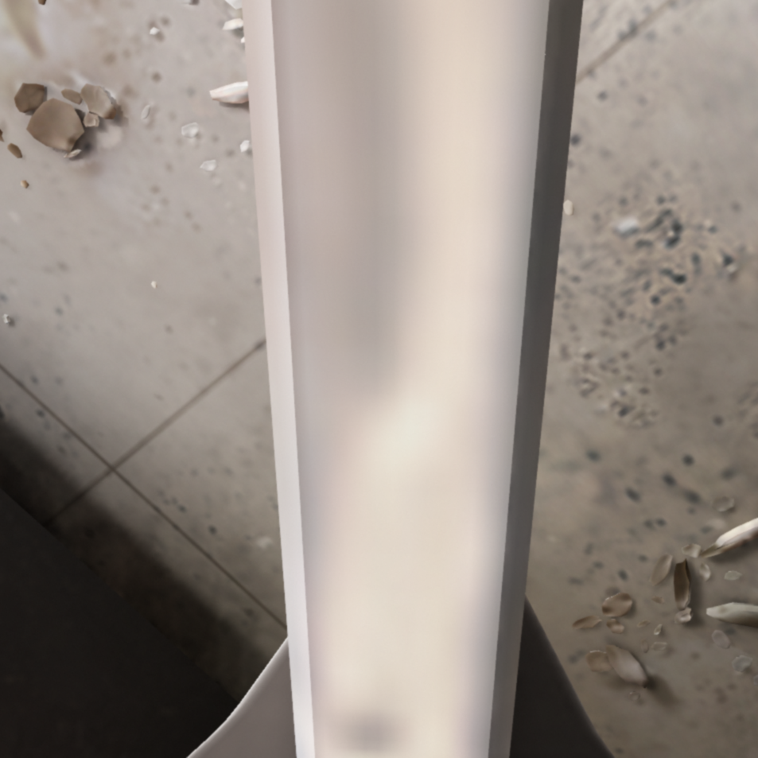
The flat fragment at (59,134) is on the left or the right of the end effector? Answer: left
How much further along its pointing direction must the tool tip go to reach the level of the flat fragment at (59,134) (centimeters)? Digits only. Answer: 31.1
